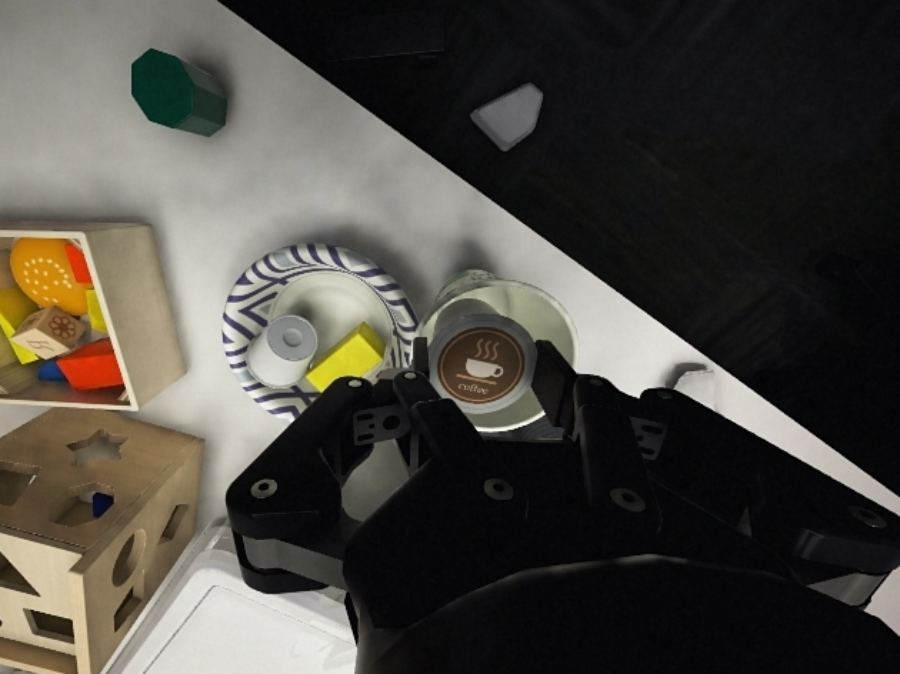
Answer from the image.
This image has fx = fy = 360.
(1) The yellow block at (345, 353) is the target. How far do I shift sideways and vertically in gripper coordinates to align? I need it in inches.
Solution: Left by 3.3 inches; down by 1.7 inches
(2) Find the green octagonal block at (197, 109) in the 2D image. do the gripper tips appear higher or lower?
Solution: Lower
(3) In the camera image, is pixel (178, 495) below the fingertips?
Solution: Yes
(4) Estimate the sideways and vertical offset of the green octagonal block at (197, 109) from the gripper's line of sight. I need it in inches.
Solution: Left by 6.5 inches; up by 4.6 inches
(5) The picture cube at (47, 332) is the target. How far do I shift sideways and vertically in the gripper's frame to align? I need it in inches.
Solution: Left by 12.6 inches; down by 1.3 inches
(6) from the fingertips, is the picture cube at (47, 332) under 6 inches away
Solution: No
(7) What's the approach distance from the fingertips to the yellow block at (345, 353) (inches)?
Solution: Approximately 3.7 inches
